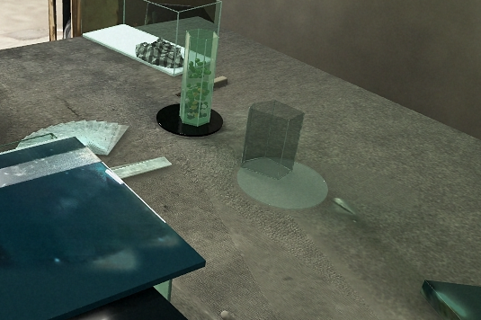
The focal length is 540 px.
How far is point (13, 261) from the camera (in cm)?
63.6
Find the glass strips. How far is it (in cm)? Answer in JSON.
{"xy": [128, 173], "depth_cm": 116.2}
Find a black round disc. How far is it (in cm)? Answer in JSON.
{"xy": [168, 116], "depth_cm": 140.6}
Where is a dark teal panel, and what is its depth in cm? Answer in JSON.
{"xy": [41, 271], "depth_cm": 62.6}
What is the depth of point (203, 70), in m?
1.291
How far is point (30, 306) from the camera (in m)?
0.579
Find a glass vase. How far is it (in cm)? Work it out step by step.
Position in the image: (195, 55)
Opposite edges: (192, 124), (203, 29)
Size in the image = sqrt((203 - 192)^2 + (124 - 29)^2) = 96 px
Real size ≈ 23.8 cm
Depth = focal length * real size / size in the image = 540 * 23.8 / 96 = 133.9 cm
